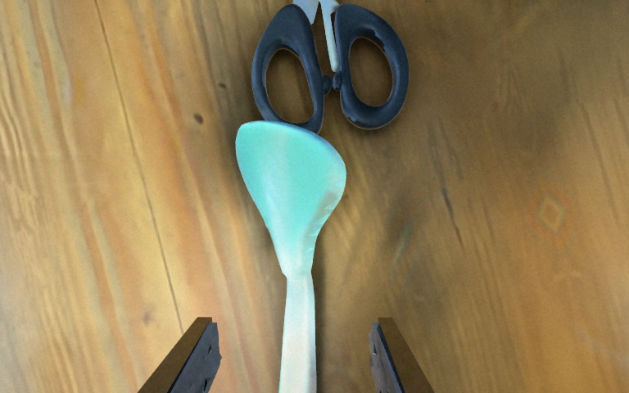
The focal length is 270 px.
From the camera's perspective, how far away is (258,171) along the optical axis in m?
0.103

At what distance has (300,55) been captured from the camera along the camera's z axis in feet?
0.382

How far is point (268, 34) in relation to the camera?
0.115 metres

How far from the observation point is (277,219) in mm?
104

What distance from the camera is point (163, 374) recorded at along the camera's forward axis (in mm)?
61

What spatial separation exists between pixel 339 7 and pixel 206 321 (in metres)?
0.131

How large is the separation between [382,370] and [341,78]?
0.106m

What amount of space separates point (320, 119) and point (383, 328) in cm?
8.2

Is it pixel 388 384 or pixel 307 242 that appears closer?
pixel 388 384

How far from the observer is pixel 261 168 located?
103mm

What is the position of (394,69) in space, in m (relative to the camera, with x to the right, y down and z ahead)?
(0.035, -0.056, 0.118)

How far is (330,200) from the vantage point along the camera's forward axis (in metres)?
0.101

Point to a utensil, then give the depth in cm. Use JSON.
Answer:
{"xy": [309, 171], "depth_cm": 10.0}

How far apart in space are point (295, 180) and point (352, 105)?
4.3 cm

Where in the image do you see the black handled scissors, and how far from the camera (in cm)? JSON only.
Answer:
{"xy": [291, 29], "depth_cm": 11.5}

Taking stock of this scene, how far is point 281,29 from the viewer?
0.376 ft

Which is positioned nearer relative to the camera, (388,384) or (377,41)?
(388,384)

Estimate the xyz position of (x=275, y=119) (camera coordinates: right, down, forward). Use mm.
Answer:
(-17, -33, 114)
